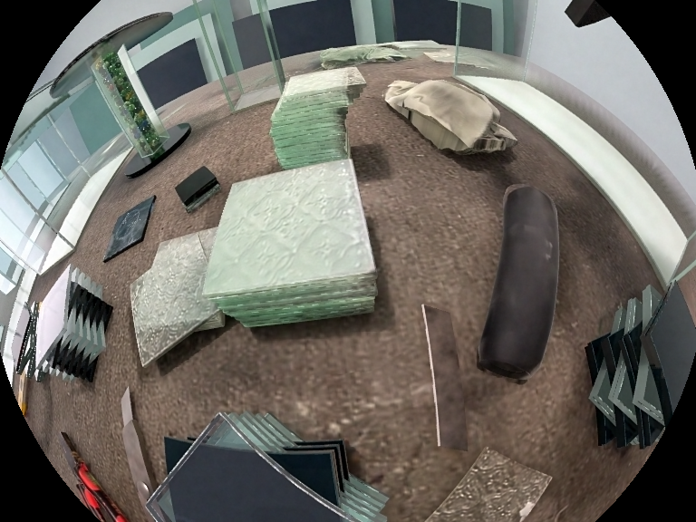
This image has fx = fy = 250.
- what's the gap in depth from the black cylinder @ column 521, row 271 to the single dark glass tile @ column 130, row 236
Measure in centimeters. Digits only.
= 11
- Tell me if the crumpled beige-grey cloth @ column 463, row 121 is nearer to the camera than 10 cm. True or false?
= false
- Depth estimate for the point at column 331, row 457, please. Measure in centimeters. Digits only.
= 8
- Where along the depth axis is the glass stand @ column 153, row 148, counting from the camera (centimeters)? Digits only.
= 36
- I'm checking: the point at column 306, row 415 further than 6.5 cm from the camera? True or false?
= true
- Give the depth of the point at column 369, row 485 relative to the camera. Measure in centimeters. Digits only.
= 10
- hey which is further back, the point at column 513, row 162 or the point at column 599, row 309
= point at column 513, row 162
